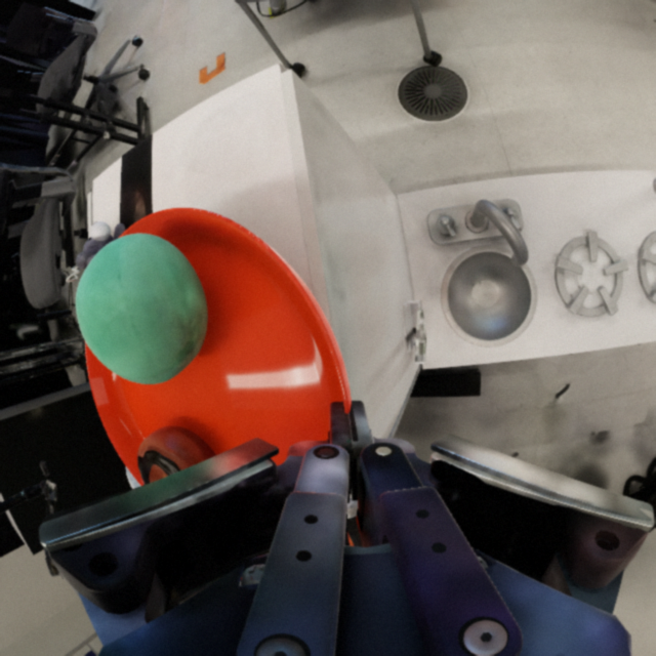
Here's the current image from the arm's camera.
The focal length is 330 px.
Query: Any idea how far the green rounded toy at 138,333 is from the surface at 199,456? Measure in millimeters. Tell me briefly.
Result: Looks like 79 millimetres.
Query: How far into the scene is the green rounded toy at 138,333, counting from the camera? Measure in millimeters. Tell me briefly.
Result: Depth: 106 millimetres.
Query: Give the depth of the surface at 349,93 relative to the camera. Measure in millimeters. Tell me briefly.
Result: The camera is 928 millimetres from the surface at 349,93.
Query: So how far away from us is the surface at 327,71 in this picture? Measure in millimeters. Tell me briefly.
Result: About 938 millimetres.
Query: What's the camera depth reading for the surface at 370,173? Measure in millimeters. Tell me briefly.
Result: The camera is 347 millimetres from the surface at 370,173.
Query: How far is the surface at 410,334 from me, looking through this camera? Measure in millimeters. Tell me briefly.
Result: Roughly 435 millimetres from the viewpoint.
